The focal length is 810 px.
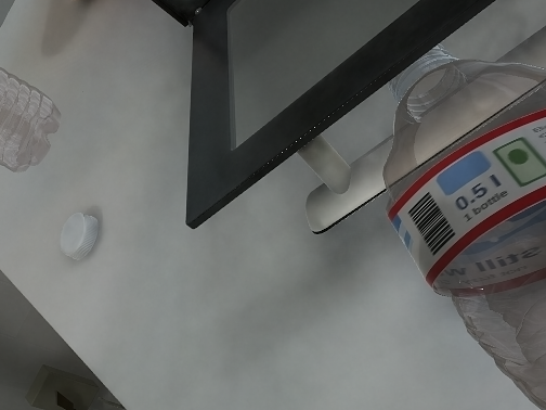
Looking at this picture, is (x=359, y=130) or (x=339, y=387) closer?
(x=339, y=387)

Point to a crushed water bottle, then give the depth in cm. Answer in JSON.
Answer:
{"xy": [498, 186], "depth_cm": 25.3}

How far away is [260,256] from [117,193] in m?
0.149

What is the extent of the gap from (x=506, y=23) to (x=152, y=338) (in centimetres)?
23.0

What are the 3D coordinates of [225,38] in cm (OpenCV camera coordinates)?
(-2.4, -8.5, 42.0)

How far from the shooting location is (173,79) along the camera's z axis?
1.681 ft

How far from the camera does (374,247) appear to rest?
13.62 inches

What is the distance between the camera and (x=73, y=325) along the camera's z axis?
18.93 inches

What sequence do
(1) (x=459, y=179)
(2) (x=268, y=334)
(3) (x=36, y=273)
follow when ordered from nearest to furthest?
(1) (x=459, y=179) < (2) (x=268, y=334) < (3) (x=36, y=273)

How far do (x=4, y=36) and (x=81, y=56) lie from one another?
0.583 ft

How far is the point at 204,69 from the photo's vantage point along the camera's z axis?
0.417 m

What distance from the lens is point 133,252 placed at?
1.534 feet

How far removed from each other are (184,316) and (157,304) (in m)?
0.026

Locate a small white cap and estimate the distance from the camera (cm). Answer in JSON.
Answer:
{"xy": [83, 231], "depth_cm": 49.5}

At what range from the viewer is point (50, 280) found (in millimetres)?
521

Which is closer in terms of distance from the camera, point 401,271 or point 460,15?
point 460,15

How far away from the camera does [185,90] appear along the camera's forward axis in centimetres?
49.8

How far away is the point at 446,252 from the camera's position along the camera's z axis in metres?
0.263

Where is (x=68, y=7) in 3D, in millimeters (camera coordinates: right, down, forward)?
(-171, -165, 676)
